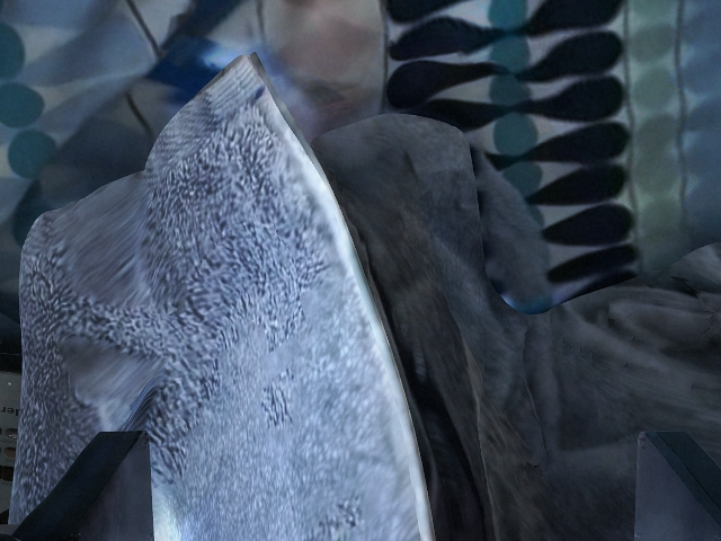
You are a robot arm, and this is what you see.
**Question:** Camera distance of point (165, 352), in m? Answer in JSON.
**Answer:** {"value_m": 0.329}

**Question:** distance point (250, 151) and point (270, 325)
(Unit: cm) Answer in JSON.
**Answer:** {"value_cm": 5.5}

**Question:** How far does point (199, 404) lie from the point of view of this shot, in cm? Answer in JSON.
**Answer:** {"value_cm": 33.1}

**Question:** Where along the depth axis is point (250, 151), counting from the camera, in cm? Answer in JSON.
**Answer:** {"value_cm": 31.0}

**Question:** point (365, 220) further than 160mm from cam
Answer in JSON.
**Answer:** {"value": true}

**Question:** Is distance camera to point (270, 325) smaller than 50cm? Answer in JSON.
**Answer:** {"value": true}

